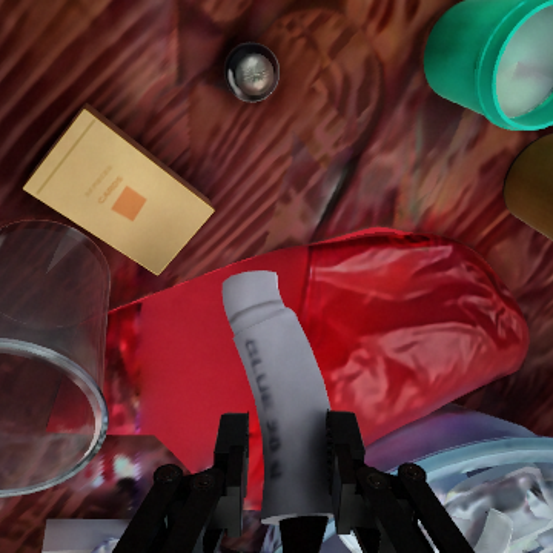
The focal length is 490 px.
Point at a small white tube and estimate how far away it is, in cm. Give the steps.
Location: (289, 453)
Edges: (258, 416), (330, 404)
Size in the image = √((330 - 258)² + (416 - 404)²) = 73 px
True size ≈ 2.3 cm
Distance = focal length · true size / size in the image = 490 · 2.3 / 73 = 15.4 cm
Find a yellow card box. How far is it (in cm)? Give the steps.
Location: (92, 162)
Edges: (53, 144), (184, 246)
Size in the image = √((184 - 53)² + (246 - 144)²) = 166 px
True size ≈ 8.8 cm
Distance = focal length · true size / size in the image = 490 · 8.8 / 166 = 26.0 cm
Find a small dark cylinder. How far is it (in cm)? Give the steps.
Location: (249, 72)
Edges: (251, 43), (251, 102)
Size in the image = 102 - 43 = 59 px
True size ≈ 3.0 cm
Distance = focal length · true size / size in the image = 490 · 3.0 / 59 = 24.9 cm
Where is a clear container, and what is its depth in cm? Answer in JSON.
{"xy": [23, 423], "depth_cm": 25.5}
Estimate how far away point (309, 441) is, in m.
0.149
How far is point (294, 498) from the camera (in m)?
0.141
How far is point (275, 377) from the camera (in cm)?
16.0
